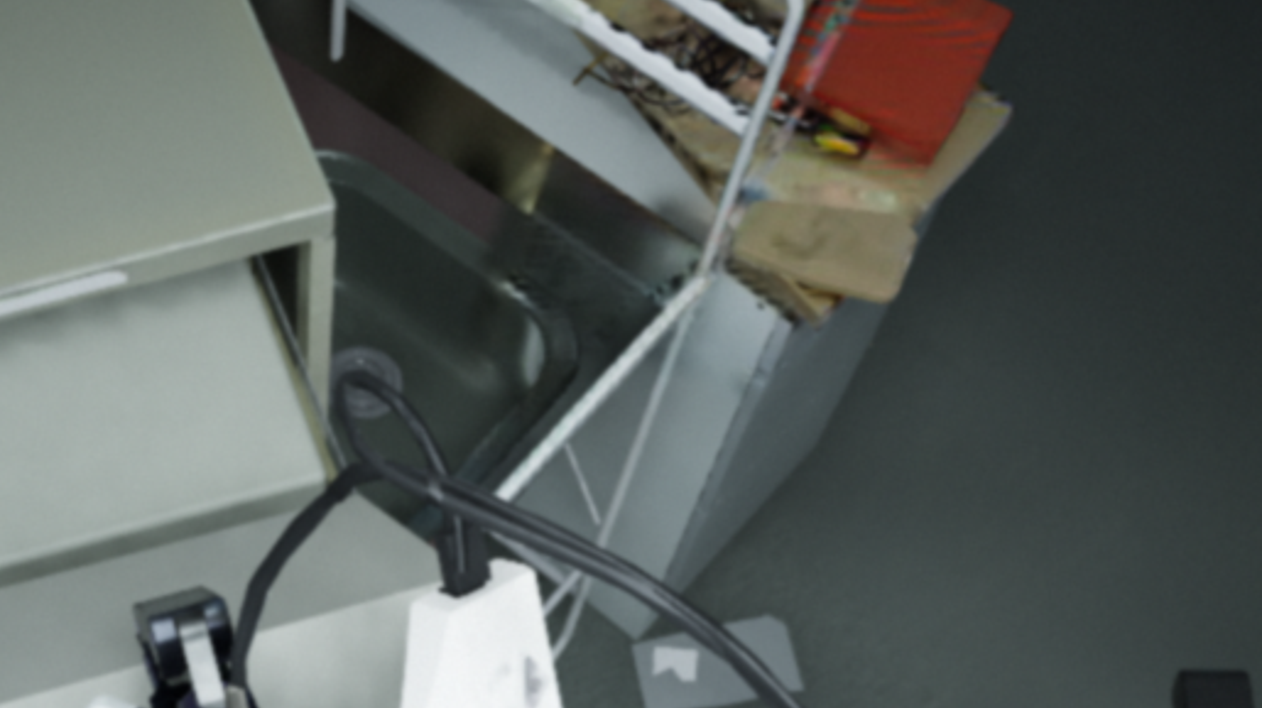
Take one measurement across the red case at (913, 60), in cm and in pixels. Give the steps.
Real size ≈ 20.4 cm
Edge pixels: (809, 8), (972, 90)
Size in pixels = sqrt((972 - 809)^2 + (90 - 8)^2) = 182 px
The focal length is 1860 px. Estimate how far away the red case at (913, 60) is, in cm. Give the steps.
Depth = focal length * real size / size in pixels = 1860 * 20.4 / 182 = 208.5 cm
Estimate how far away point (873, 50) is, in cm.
207.7
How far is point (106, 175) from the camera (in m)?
1.004
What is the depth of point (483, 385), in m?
2.062
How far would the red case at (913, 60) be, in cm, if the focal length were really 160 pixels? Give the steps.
Depth = focal length * real size / size in pixels = 160 * 20.4 / 182 = 17.9 cm
